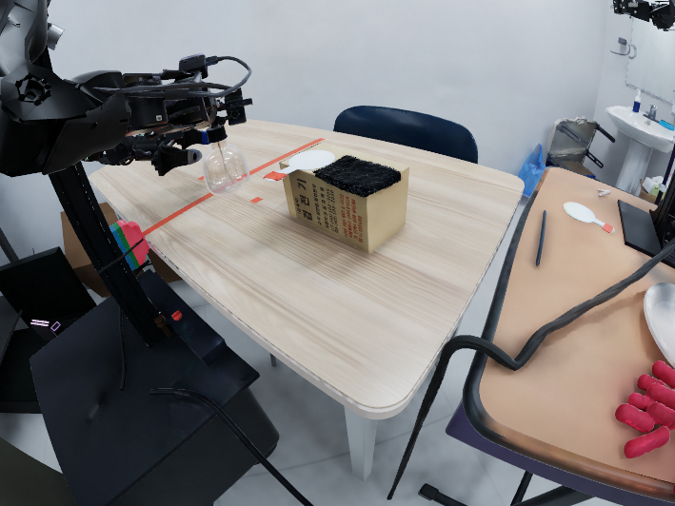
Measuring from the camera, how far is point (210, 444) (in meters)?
0.56

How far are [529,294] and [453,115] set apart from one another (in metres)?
1.47

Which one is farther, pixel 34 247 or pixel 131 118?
pixel 34 247

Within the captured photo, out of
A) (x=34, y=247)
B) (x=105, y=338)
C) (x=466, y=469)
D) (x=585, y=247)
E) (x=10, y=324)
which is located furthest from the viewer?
(x=34, y=247)

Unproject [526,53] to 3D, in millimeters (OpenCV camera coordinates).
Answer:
(1105, -1150, 1394)

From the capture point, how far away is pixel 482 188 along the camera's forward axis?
0.59m

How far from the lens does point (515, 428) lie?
23.7 centimetres

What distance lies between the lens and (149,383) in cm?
53.5

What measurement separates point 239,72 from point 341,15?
0.49 m

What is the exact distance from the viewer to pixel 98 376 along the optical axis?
53.8 centimetres

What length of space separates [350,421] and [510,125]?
6.257 feet

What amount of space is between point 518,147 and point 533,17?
85.7cm

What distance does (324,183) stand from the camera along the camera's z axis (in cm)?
43.5

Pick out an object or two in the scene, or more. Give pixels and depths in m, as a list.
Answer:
- white round paddle (301, 162): 0.472 m
- black fur cloth (364, 184): 0.392 m
- clear round container (223, 167): 0.577 m

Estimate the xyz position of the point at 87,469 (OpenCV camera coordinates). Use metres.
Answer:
(-0.461, 0.405, 0.372)

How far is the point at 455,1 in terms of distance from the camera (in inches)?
45.11

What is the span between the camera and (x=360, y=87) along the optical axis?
1.33m
